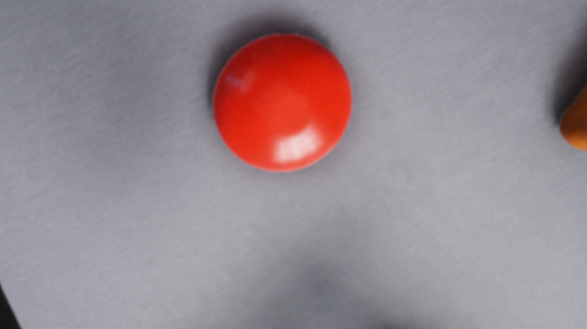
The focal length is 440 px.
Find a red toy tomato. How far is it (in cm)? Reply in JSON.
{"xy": [262, 110], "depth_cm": 15.4}
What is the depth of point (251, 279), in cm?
19.5
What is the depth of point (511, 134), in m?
0.185
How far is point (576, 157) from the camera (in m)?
0.191
